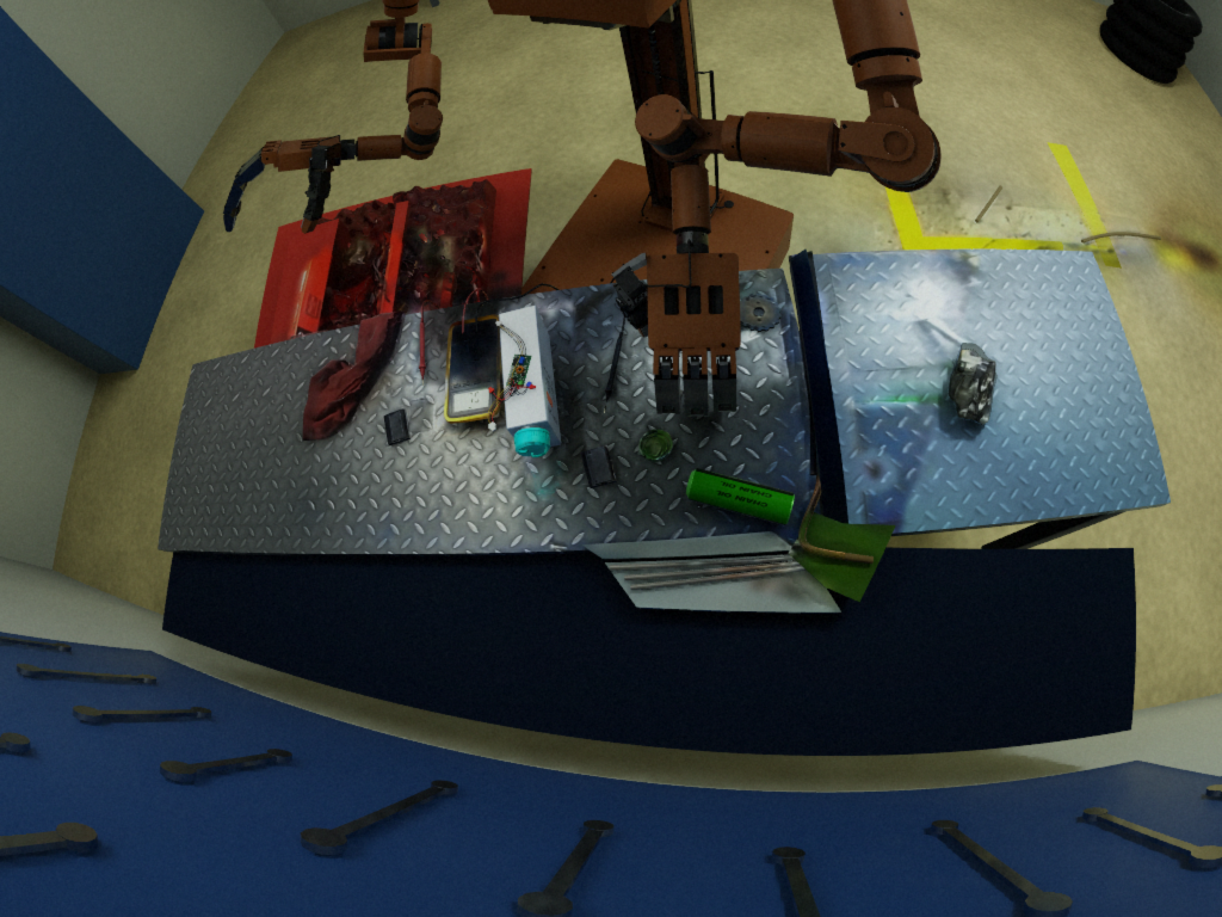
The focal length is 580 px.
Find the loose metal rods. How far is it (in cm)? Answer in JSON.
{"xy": [778, 568], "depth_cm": 79.4}
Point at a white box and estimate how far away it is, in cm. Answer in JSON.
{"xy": [538, 407], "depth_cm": 83.7}
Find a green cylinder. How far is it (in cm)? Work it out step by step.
Position in the image: (773, 499)
Edges: (687, 482), (791, 509)
Span in pixels = √((791 - 687)² + (509 - 482)²) = 107 px
Real span ≈ 15.2 cm
Depth = focal length · real span / span in pixels = 580 · 15.2 / 107 = 82.4 cm
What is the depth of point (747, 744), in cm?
76.0
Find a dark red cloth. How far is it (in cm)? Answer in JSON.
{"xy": [326, 389], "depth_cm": 101.1}
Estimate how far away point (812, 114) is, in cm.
198.2
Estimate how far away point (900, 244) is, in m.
1.741
